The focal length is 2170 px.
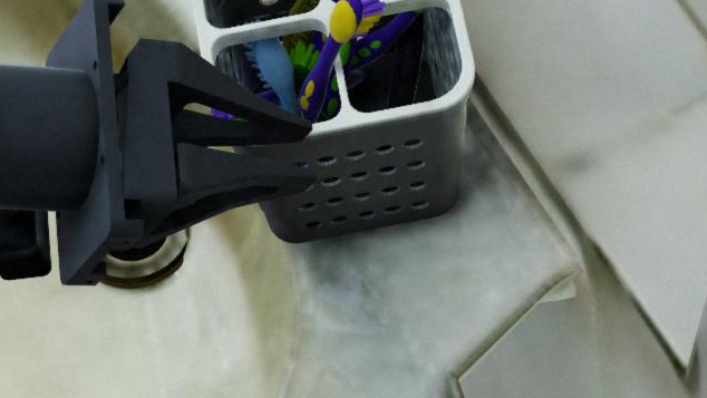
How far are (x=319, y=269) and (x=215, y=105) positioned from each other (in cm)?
20.1

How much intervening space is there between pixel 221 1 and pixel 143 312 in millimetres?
252

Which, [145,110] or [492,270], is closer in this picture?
[145,110]

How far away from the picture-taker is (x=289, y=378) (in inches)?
40.85

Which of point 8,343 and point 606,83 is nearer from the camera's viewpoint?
point 606,83

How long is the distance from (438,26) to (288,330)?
18.8cm

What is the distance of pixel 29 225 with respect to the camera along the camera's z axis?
91.2 cm

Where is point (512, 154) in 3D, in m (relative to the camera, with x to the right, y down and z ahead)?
(0.078, -0.022, 1.065)

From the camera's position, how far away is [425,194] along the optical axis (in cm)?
102.1

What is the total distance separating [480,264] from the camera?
104.4 centimetres

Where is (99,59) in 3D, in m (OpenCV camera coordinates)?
(-0.098, -0.054, 0.843)

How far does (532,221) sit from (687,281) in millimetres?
88

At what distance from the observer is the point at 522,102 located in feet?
3.44

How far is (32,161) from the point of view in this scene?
2.717 feet

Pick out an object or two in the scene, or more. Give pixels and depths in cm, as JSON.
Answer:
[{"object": "toothbrush", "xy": [350, 15], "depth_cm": 89.9}]

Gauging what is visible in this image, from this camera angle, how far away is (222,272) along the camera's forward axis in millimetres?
1194

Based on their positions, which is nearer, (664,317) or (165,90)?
(165,90)

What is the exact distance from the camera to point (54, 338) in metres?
1.19
